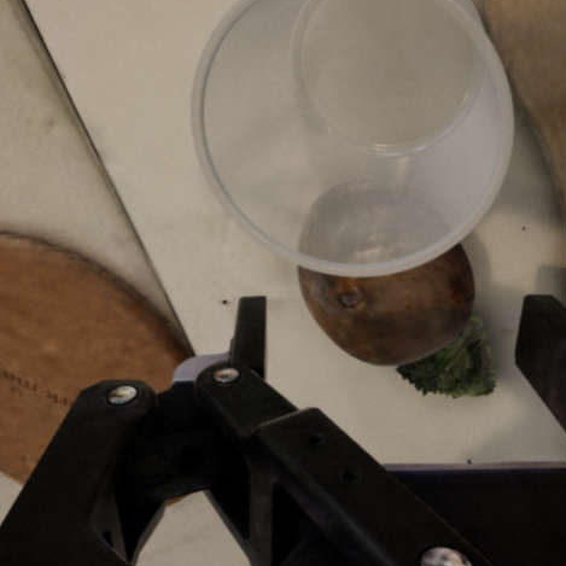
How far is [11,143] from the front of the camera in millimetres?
248

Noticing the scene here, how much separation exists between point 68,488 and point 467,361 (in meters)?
0.16

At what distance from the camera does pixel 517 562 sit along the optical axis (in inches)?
3.17

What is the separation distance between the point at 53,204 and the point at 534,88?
0.19m

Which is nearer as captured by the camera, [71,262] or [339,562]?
[339,562]

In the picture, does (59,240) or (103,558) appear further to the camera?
(59,240)

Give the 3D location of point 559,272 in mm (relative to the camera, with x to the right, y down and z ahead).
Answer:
(91, -4, 201)

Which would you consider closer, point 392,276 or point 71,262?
point 392,276

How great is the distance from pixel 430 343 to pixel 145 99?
0.12 m

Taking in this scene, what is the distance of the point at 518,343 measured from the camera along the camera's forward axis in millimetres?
167

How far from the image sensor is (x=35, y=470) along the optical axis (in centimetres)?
9.3

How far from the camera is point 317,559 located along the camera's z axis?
0.272 feet

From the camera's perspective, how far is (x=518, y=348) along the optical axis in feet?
0.55

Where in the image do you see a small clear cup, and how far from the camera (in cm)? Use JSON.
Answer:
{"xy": [361, 136], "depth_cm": 19.4}

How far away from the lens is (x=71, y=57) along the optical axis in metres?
0.21

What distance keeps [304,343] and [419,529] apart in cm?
17.3

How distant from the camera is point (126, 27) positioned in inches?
7.76

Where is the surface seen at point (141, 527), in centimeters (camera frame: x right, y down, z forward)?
(-2.6, 4.4, 11.3)
